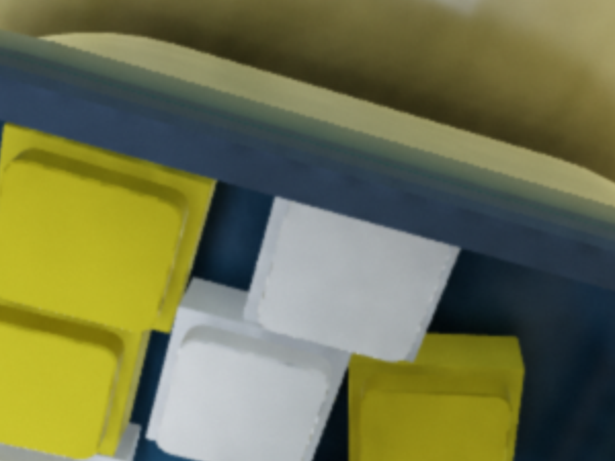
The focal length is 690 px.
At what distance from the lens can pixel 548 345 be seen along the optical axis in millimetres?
131

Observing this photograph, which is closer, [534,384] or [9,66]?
[9,66]

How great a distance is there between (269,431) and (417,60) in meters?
0.07

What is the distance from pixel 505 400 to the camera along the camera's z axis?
11.9cm

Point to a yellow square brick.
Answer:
[460,435]

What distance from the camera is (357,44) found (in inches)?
4.36

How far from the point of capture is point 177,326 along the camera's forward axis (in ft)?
0.41

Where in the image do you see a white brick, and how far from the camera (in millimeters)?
[259, 396], 125 millimeters

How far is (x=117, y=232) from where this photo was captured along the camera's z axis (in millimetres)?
111

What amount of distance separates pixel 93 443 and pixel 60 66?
0.09m

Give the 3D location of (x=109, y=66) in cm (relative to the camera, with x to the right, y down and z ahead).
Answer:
(-1.7, -1.5, 6.2)

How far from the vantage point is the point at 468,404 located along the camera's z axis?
0.12 m

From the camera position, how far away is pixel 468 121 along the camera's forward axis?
0.12m

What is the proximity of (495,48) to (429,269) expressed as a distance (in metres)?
0.04

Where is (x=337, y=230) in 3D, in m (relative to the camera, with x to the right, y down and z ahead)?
(0.005, 0.000, 0.107)

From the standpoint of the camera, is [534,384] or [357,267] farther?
[534,384]

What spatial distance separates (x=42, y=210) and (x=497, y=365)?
0.08 meters

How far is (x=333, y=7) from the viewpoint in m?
0.11
